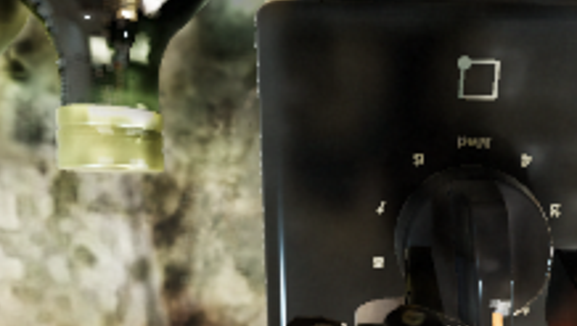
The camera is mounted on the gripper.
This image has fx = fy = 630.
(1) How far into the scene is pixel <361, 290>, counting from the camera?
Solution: 201 millimeters
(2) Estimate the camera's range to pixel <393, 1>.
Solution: 185 millimeters
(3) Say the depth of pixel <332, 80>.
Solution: 187 millimeters
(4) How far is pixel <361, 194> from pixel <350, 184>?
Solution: 5 millimeters
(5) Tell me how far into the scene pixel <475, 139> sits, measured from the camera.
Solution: 186 millimeters
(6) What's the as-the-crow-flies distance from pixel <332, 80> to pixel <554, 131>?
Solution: 68 millimeters
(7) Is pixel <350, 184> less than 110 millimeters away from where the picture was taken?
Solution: no
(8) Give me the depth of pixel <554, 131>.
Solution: 183 millimeters
